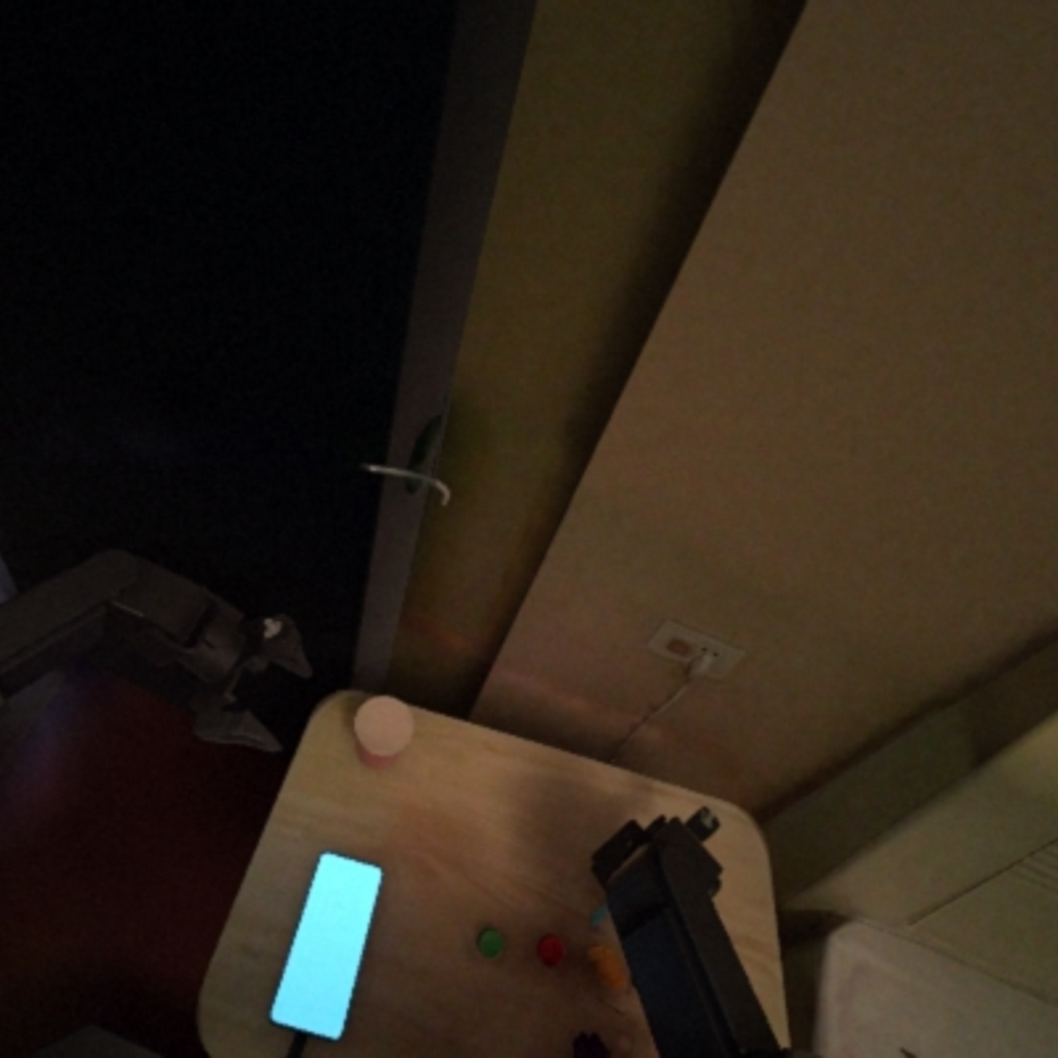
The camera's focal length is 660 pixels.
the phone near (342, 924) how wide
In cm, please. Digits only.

7.2

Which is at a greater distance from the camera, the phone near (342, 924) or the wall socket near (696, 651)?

wall socket

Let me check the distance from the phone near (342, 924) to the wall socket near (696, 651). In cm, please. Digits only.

57.7

